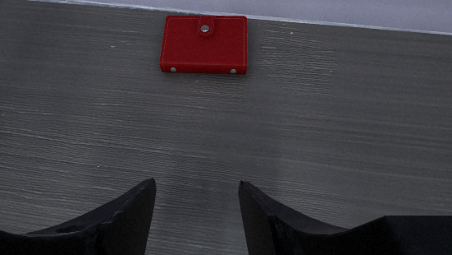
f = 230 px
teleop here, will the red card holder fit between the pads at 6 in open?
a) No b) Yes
b) Yes
